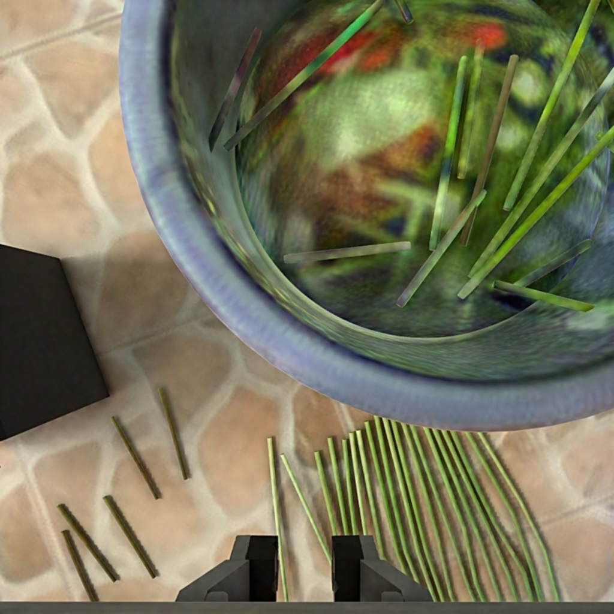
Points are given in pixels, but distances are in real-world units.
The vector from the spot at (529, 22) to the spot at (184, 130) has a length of 18.5 centimetres.
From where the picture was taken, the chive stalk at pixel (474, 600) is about 41.7 centimetres away.
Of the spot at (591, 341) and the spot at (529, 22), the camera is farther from the spot at (529, 22).
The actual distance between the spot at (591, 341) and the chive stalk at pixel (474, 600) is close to 36.5 centimetres.
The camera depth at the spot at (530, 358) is 17.2 centimetres.
